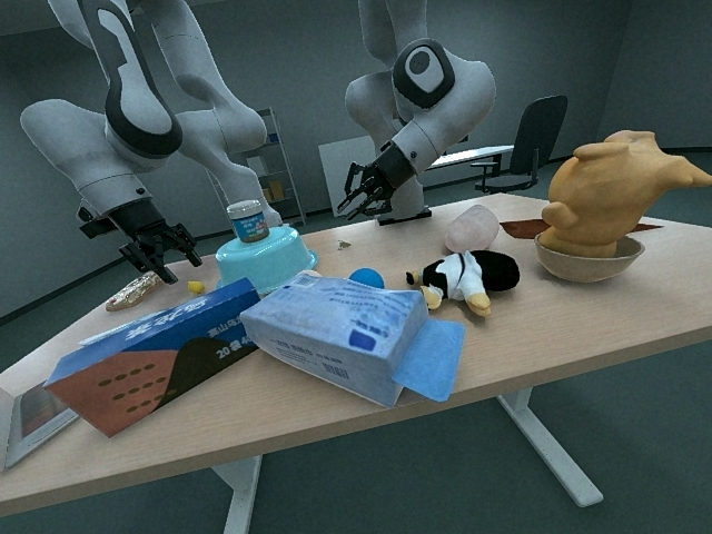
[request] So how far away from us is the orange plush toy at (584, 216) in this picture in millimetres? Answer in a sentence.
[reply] In camera coordinates, the orange plush toy at (584, 216) has a depth of 275 mm.
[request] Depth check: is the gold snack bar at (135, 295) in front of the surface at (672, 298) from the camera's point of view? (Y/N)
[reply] N.
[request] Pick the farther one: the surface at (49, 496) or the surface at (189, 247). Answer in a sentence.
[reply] Of the surface at (49, 496) and the surface at (189, 247), the more distant from the viewpoint is the surface at (189, 247).
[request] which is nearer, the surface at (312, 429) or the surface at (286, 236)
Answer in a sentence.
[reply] The nearer to the camera, of the surface at (312, 429) and the surface at (286, 236), is the surface at (312, 429).
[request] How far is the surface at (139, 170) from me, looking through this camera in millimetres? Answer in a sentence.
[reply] The surface at (139, 170) has a depth from the camera of 470 mm.
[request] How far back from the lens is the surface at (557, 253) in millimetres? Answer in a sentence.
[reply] The range from the camera to the surface at (557, 253) is 315 mm.
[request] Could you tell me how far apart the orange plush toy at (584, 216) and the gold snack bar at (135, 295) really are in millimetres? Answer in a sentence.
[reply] The actual distance between the orange plush toy at (584, 216) and the gold snack bar at (135, 295) is close to 866 mm.
